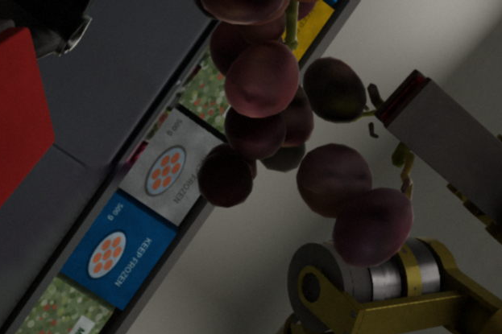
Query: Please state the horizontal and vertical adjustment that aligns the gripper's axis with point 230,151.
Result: 18 mm left, 69 mm down
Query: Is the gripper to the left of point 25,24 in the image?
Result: No
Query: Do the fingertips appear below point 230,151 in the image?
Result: No
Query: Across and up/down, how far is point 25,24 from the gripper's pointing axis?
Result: 180 mm left, 67 mm down
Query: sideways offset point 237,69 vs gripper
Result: 13 mm left
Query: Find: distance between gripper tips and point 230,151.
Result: 119 mm
